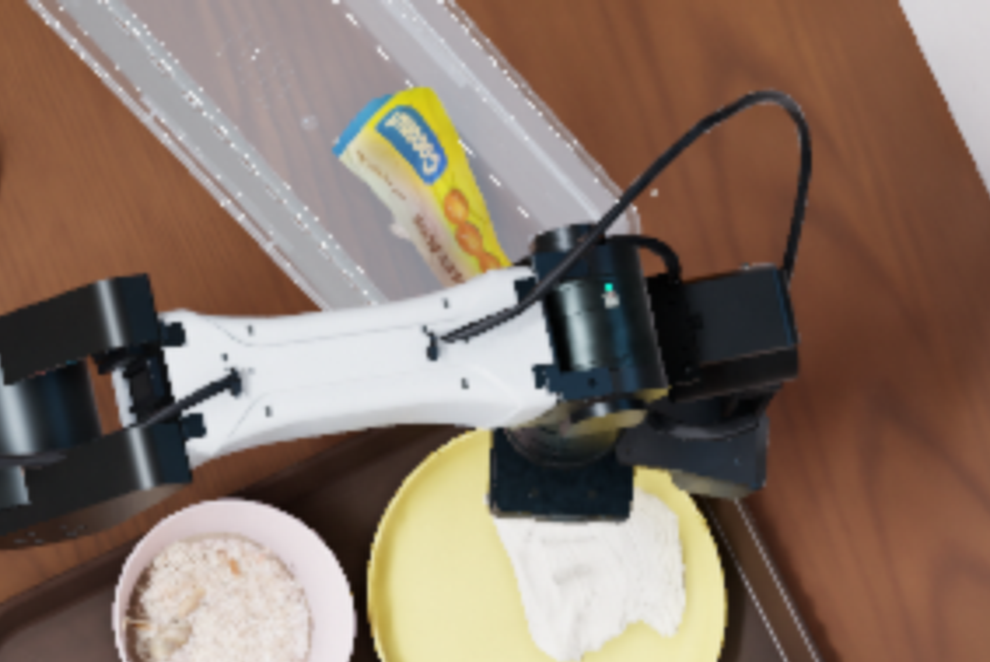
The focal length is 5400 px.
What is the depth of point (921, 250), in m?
2.842
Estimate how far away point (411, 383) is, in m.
2.320
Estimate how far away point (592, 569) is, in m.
2.747
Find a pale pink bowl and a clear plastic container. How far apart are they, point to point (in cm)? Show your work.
Pale pink bowl: at (316, 562), depth ≈ 268.2 cm
Clear plastic container: at (57, 12), depth ≈ 271.2 cm
Difference in the image plane ≈ 30.8 cm
Depth difference = 271.2 − 268.2 = 3.0 cm
Straight-line distance = √(difference in the image plane² + depth difference²) = √(30.8² + 3.0²) = 30.9 cm
